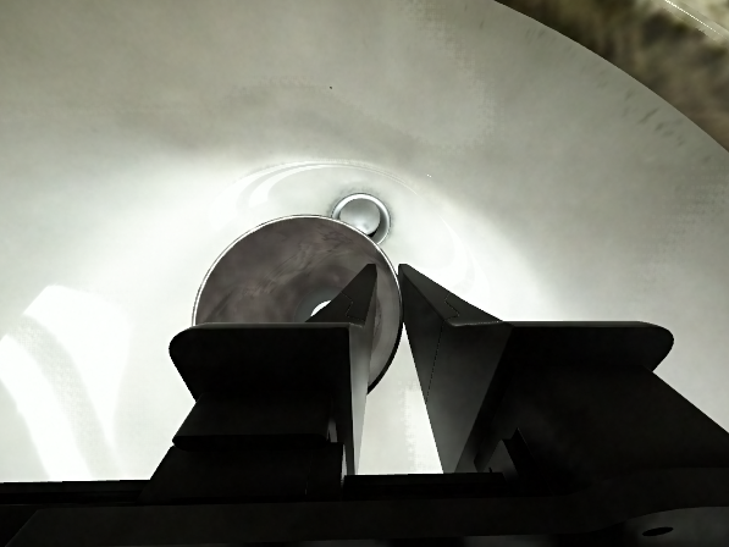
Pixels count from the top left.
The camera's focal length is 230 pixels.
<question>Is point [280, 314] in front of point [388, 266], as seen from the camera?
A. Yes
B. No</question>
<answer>B</answer>
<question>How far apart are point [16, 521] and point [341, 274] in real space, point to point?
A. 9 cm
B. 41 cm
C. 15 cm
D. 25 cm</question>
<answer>C</answer>
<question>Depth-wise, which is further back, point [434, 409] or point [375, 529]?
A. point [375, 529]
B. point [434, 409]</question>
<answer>B</answer>
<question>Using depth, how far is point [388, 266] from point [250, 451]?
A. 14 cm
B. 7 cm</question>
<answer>B</answer>
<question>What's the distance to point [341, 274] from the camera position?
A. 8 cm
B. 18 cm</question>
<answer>B</answer>
